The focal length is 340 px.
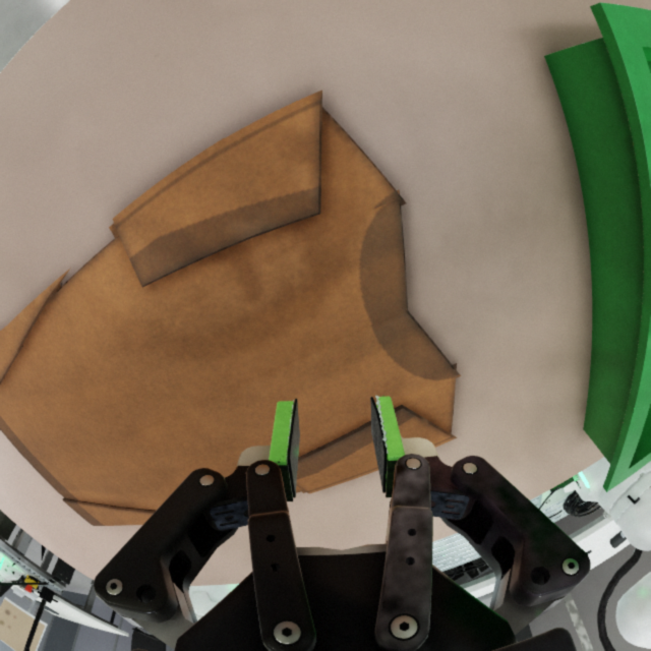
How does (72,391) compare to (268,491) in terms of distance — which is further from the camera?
(72,391)

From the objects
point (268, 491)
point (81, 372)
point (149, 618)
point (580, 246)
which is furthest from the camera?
point (81, 372)

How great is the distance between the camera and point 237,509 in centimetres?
9.8

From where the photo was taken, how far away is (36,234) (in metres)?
0.165

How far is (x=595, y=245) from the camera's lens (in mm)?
177

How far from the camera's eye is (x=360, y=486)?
27.6 cm

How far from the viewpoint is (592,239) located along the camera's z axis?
0.584 ft

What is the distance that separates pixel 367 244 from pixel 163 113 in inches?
5.37

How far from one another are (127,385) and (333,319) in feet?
0.511

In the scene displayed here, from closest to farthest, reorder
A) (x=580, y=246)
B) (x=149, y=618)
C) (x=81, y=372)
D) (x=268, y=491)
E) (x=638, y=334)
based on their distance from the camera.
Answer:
(x=149, y=618), (x=268, y=491), (x=638, y=334), (x=580, y=246), (x=81, y=372)

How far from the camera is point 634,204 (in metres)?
0.125

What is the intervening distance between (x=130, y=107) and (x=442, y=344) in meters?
0.242

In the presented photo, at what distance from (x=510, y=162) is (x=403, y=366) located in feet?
0.477

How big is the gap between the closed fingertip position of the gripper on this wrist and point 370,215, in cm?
10.4

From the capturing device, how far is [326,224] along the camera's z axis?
0.173 meters

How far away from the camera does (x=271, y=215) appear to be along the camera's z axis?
0.542ft

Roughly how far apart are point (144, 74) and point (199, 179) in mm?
76

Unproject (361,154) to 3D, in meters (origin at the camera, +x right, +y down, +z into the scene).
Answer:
(0.018, -0.087, 0.157)

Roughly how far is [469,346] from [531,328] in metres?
0.052

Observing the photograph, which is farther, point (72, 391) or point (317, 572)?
point (72, 391)

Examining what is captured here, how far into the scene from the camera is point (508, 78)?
0.456 ft

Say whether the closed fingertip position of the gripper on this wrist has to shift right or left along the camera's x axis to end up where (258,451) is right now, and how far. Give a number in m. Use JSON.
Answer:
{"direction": "left", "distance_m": 0.029}

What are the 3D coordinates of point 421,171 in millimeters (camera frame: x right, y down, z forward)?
(52, -84, 166)

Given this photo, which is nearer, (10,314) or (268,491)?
(268,491)

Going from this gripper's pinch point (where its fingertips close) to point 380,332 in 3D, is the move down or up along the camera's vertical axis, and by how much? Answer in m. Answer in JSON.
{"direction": "up", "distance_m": 0.038}

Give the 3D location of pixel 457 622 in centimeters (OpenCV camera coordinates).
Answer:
(3.1, 7.0, 5.4)

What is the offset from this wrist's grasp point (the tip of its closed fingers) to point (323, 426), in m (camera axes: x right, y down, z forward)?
(-0.005, 0.031, 0.084)
